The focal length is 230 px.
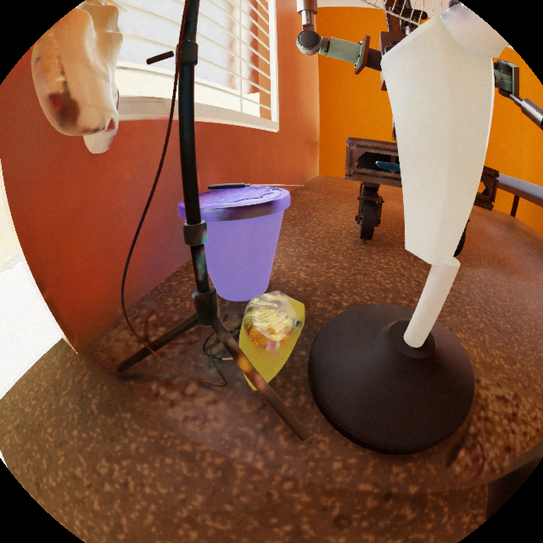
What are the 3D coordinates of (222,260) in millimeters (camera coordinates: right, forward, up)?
(-92, 420, 20)

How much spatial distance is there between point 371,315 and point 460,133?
0.328m

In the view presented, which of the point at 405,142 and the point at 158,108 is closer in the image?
the point at 405,142

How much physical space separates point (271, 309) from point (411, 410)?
0.785 feet

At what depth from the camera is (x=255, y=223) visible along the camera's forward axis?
379 millimetres

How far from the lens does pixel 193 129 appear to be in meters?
0.190

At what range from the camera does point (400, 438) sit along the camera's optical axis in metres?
0.195

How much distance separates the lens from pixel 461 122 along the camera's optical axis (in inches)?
5.10

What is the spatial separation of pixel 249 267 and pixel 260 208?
127 mm

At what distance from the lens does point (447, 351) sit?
0.280m

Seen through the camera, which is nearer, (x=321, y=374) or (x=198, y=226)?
(x=198, y=226)

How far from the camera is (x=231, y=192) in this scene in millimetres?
482

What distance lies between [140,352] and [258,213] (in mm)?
296

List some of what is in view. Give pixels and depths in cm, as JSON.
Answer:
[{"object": "yellow packaging", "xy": [271, 329], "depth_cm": 26.5}, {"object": "black tripod stand", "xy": [207, 311], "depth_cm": 28.3}, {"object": "hanging beige cloth", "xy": [92, 108], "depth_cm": 15.6}]

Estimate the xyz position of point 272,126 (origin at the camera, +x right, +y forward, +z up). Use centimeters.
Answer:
(0.7, 107.8, 79.9)

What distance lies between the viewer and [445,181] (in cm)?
17.2

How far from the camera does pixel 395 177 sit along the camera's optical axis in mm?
582

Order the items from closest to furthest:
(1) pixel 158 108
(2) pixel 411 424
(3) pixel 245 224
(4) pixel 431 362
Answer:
(2) pixel 411 424 < (4) pixel 431 362 < (3) pixel 245 224 < (1) pixel 158 108
